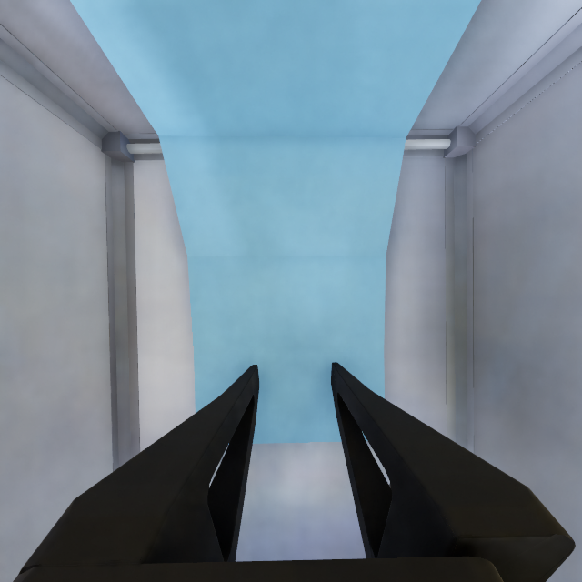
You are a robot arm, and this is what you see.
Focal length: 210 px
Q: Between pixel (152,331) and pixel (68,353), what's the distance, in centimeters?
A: about 3.2 centimeters
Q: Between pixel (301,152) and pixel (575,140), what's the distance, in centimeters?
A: about 9.3 centimeters
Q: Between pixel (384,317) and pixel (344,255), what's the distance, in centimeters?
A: about 4.0 centimeters
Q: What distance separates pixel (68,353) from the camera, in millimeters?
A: about 87 millimeters
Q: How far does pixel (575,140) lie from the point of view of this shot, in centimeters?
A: about 6.8 centimeters
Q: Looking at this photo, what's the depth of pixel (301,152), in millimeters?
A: about 89 millimeters
